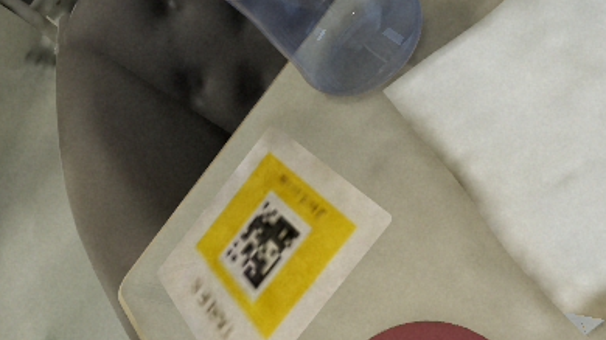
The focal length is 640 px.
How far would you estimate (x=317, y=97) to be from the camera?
0.339m

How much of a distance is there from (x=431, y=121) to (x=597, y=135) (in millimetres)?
65

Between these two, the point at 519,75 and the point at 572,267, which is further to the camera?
the point at 519,75

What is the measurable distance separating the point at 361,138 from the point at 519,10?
87 mm

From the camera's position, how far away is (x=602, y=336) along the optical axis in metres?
0.202

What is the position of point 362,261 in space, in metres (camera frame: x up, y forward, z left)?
(-0.039, 0.272, -0.025)

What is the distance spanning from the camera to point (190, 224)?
35.6 centimetres

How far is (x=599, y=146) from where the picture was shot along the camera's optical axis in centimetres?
22.3

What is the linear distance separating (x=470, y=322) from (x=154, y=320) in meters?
0.177

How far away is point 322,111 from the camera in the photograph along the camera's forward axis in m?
0.332

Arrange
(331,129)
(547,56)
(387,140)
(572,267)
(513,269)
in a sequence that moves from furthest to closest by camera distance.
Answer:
1. (331,129)
2. (387,140)
3. (547,56)
4. (513,269)
5. (572,267)

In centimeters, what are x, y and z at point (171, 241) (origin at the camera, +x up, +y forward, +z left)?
(-4.1, 36.0, 7.4)

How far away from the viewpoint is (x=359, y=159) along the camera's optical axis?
0.300m

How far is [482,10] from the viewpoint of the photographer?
11.67 inches

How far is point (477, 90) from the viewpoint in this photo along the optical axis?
0.860 ft

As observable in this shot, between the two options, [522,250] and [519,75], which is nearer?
[522,250]

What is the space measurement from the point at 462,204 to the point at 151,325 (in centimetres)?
17.9
